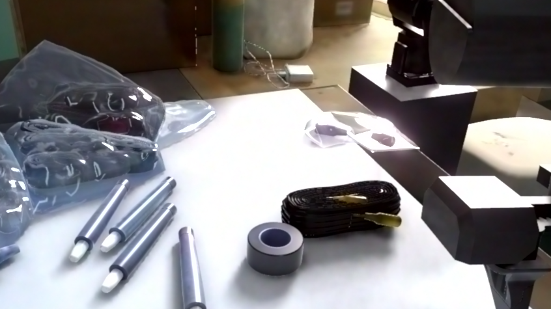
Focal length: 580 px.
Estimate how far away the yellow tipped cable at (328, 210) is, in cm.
55.6
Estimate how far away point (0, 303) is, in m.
0.448
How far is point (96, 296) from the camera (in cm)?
46.1
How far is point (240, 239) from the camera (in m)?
0.535
